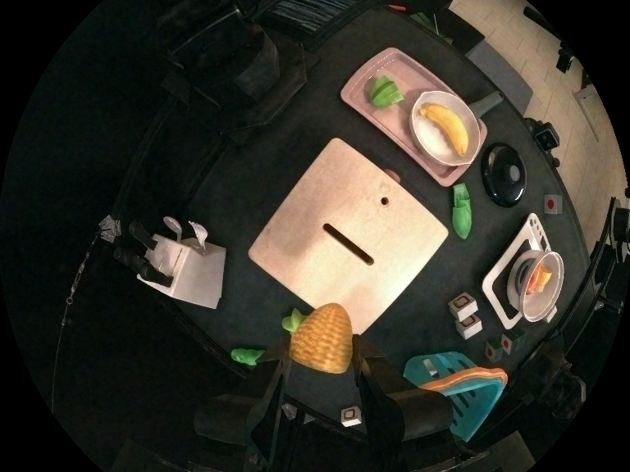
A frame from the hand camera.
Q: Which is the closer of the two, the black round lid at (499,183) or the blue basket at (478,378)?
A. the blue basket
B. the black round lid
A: A
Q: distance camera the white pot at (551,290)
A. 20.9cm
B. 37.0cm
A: A
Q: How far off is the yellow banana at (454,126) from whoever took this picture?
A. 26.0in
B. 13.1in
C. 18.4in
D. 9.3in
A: D
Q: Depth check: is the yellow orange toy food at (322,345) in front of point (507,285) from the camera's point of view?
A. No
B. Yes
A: B
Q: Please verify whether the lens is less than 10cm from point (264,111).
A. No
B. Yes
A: A
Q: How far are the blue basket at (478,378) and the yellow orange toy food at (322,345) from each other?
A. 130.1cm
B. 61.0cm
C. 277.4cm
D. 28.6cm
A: D
